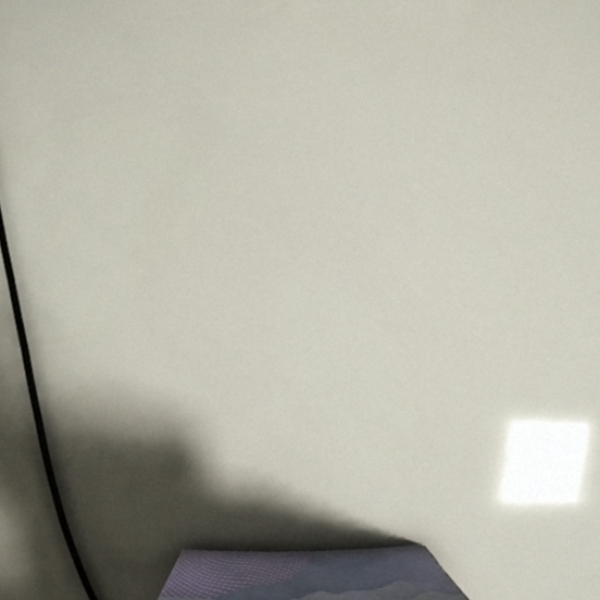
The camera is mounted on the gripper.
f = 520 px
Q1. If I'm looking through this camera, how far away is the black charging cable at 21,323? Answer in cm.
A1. 22.0 centimetres

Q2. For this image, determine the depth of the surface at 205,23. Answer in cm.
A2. 24.5 centimetres

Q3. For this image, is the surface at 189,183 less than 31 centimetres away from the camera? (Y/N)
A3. Y

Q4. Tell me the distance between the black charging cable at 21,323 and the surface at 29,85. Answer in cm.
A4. 13.0 centimetres

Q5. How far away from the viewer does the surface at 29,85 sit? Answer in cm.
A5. 23.7 centimetres

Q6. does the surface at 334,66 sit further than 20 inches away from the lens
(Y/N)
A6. N

